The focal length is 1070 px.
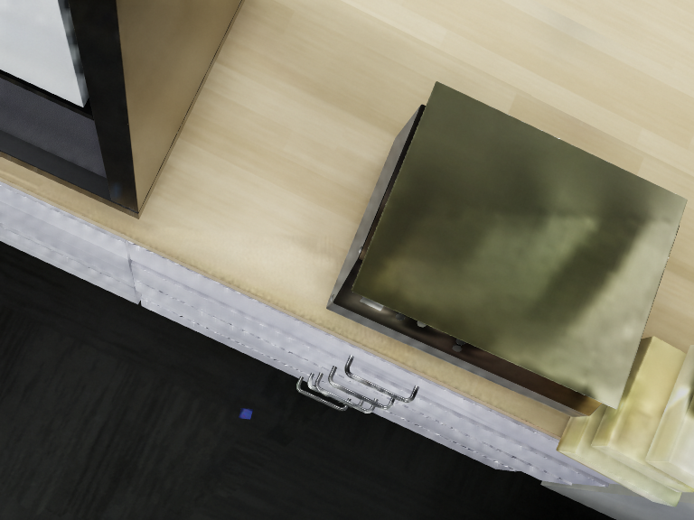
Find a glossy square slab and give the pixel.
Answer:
[501,190]

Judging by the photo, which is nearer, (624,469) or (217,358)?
(624,469)

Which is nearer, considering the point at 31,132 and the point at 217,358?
the point at 31,132

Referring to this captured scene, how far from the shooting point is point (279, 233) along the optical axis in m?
1.375

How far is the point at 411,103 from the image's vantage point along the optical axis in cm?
143.6

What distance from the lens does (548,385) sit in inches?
51.04

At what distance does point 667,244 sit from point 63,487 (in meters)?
1.319

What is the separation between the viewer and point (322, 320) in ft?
4.482

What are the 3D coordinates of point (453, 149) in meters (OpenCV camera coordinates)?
(0.123, -0.129, 1.244)

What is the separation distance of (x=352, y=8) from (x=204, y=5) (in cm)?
41.6

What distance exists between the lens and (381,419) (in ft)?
7.257

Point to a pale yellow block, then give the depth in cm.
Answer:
(654, 355), 132.1 cm

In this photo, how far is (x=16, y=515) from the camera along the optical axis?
206.0 cm

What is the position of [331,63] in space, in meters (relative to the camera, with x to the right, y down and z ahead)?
(-0.021, -0.262, 1.425)

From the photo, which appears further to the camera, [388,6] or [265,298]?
[388,6]

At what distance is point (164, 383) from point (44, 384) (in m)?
0.234

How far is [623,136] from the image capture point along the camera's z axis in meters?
1.482

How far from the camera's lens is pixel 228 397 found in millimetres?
2166

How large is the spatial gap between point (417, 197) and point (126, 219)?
0.376 meters

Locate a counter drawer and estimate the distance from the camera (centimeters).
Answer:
(227, 341), 200.7 centimeters
